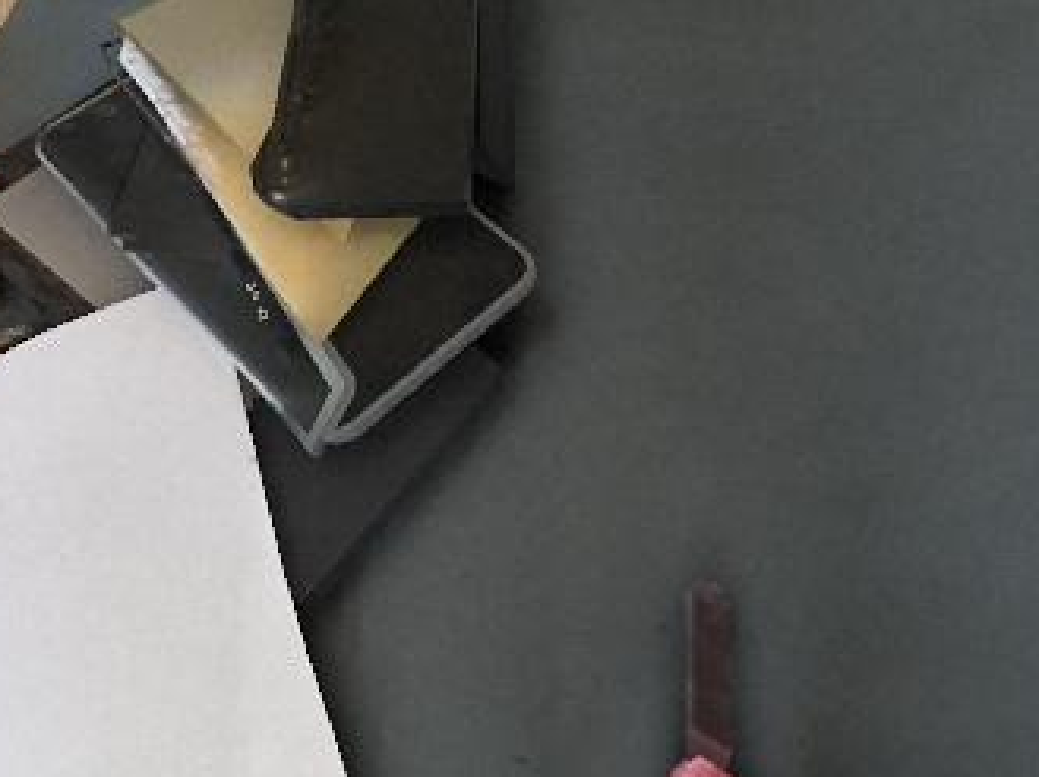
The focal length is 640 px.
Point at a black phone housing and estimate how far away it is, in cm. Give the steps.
Pixel: (358, 86)
Edge pixels: (288, 40), (476, 47)
Size in pixels = sqrt((476 - 288)^2 + (47 - 40)^2) = 188 px
Real size ≈ 5.4 cm
Distance = focal length * real size / size in pixels = 640 * 5.4 / 188 = 18.4 cm
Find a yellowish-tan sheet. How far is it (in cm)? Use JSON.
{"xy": [288, 257], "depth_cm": 15.9}
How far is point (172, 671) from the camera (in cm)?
13.7
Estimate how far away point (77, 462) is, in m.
0.153
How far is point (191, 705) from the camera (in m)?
0.135
